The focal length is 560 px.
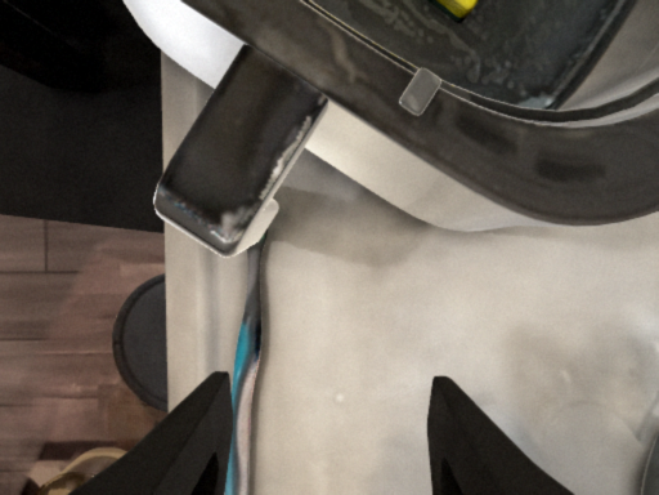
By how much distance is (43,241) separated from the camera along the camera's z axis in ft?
4.07

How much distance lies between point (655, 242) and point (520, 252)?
0.08m

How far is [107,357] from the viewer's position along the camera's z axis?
1255 mm

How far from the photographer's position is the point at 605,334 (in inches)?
12.49

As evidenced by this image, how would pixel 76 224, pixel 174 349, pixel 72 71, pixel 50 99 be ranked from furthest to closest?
pixel 76 224 > pixel 50 99 > pixel 72 71 > pixel 174 349

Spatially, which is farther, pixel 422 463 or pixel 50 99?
pixel 50 99

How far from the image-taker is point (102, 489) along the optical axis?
0.07m

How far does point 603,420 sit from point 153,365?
80.0 cm

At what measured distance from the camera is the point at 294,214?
31.4 cm

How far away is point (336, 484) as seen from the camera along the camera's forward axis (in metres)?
0.32

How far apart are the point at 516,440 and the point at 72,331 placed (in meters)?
1.16

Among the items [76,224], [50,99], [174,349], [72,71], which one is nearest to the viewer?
[174,349]

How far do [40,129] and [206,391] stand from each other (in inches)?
41.05

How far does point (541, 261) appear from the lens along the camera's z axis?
0.32 m

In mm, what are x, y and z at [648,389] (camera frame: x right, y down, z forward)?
(181, 81, 319)

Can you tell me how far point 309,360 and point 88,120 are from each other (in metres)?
0.84

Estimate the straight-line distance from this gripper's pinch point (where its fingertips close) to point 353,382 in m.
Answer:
0.21

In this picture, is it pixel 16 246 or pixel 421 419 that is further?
pixel 16 246

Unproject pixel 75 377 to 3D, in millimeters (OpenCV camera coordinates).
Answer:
(-569, 290, 1257)

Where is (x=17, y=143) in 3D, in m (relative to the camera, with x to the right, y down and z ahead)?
(-0.551, -0.183, 0.990)

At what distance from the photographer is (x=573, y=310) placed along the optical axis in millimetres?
316

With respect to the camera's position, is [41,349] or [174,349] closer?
[174,349]

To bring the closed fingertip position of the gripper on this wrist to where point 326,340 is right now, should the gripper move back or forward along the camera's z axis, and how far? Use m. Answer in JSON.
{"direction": "forward", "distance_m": 0.206}

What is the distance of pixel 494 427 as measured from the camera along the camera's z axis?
0.09 meters

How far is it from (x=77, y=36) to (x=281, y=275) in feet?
2.86

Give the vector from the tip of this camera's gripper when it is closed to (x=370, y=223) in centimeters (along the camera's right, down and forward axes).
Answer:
(2.2, -4.3, 20.3)

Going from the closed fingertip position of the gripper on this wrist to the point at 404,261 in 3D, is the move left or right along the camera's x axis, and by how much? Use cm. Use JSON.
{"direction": "right", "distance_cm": 4.2}
